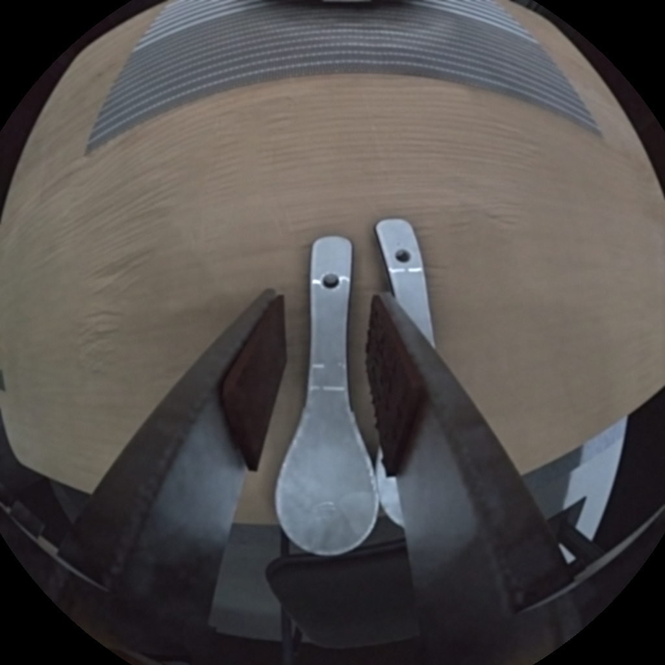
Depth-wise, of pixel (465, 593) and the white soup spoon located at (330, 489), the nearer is pixel (465, 593).
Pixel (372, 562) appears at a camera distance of 12 inches.
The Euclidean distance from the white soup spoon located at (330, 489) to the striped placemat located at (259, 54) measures 10 inches.
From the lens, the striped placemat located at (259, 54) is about 4 inches away.
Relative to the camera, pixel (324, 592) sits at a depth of 11 inches.
